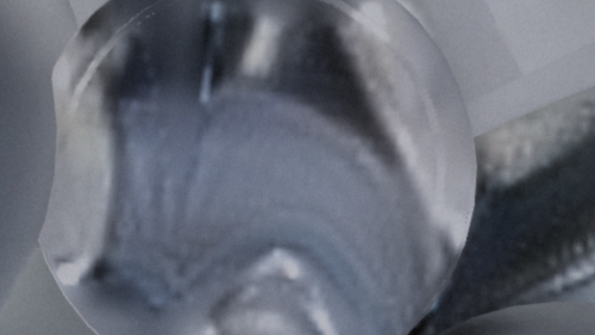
**Question:** The clear cylinder near column 309, row 146 — depth in inches?
**Answer:** Around 2.9in.

**Question:** For this image, determine the depth of pixel column 62, row 16. Use inches.
**Answer:** Around 3.3in.

**Question:** Less than 6in from the camera: is that where pixel column 386, row 150 is?
**Answer:** Yes.

**Question:** How far from the camera would you say pixel column 200, row 192 is in inches?
**Answer:** Around 2.8in.

**Question:** Tell me if pixel column 292, row 213 is nearer to the camera than 2in.
**Answer:** No.

**Question:** Please tell me the depth of pixel column 402, row 266 as seen from the camera. Use inches.
**Answer:** Around 2.9in.

**Question:** Looking at this photo, is pixel column 88, row 11 or pixel column 106, row 6 farther from where the picture was taken?
**Answer:** Pixel column 88, row 11.

**Question:** how far apart pixel column 62, row 16 and the clear cylinder near column 309, row 146
Use inches.
**Answer:** Around 2.3in.

